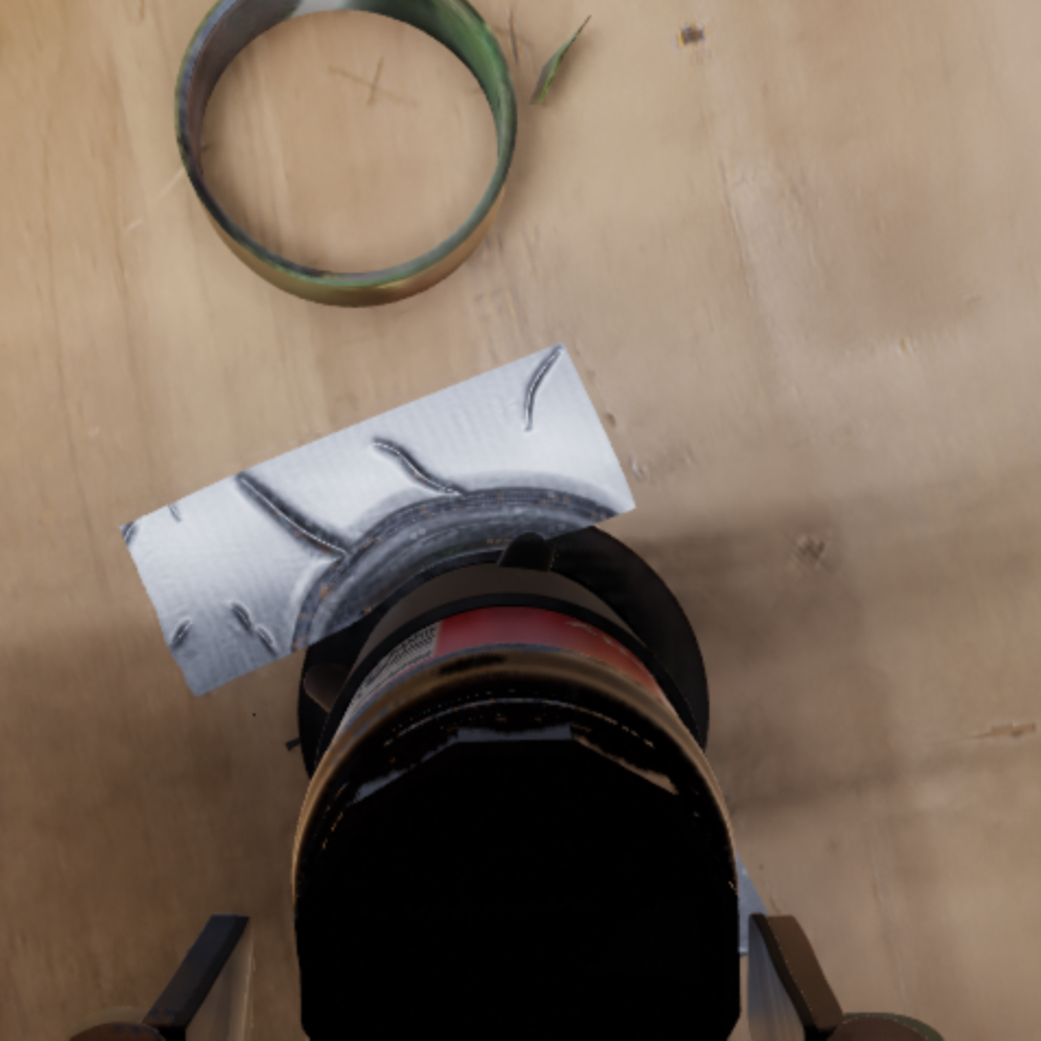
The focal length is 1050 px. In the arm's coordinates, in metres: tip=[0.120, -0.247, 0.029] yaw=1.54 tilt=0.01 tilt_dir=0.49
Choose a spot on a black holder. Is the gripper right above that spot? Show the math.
Black holder: at (601, 572)
Where the gripper would land: (500, 792)
Offset right in the image ≈ 0.026 m
Offset up in the image ≈ 0.056 m
Image right, in the arm's axes = (cos(yaw), sin(yaw)) = (cos(1.54), sin(1.54)) = (0.031, 1.000)
Image up, in the arm's axes = (-sin(yaw), cos(yaw)) = (-1.000, 0.031)
Move = offset right × image right + offset up × image up = 0.026 × (0.031, 1.000) + 0.056 × (-1.000, 0.031) = (-0.055, 0.028) m
Target = tip + move = (0.120, -0.247) + (-0.055, 0.028) = (0.065, -0.219) m
Distance to move = √((-0.055)² + 0.028²) = 0.062 m
Lined up (within 0.02 m)? 0.062 ≥ 0.02, so no
